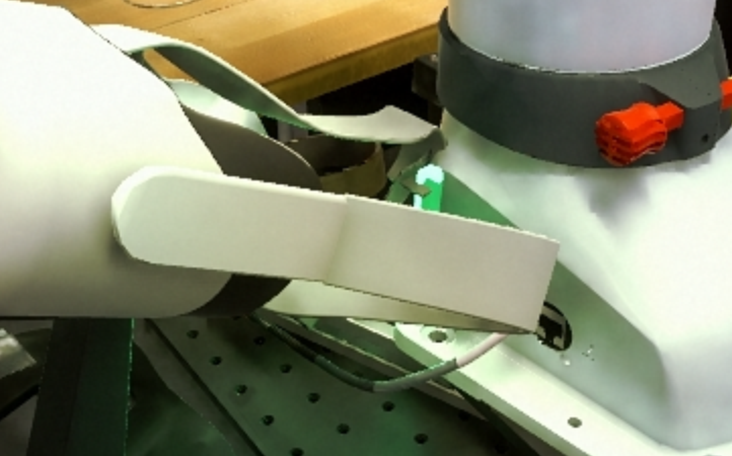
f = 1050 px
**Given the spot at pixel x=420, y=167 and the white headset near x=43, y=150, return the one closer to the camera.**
the white headset near x=43, y=150

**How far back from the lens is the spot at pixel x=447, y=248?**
366 mm

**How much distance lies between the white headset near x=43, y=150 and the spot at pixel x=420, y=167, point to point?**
203 mm

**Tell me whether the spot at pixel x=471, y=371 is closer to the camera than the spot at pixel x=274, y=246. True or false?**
false

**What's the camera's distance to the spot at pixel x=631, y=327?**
409 mm

